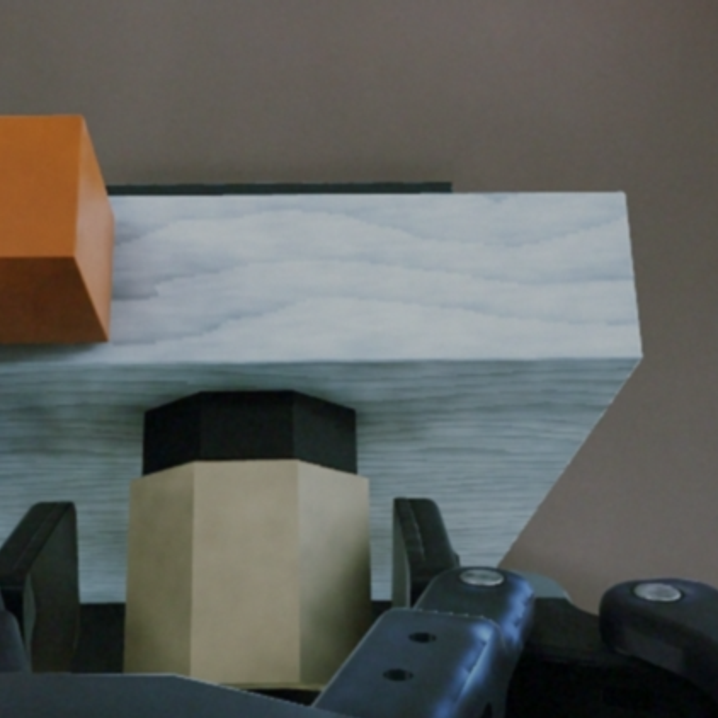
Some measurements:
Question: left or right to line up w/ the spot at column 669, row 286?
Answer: Right.

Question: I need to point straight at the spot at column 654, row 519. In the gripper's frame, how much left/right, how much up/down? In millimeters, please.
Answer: Right by 106mm, down by 40mm.

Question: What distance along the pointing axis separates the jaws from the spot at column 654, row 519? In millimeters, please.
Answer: Around 162mm.

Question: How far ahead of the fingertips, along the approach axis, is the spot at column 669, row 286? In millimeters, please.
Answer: Around 196mm.

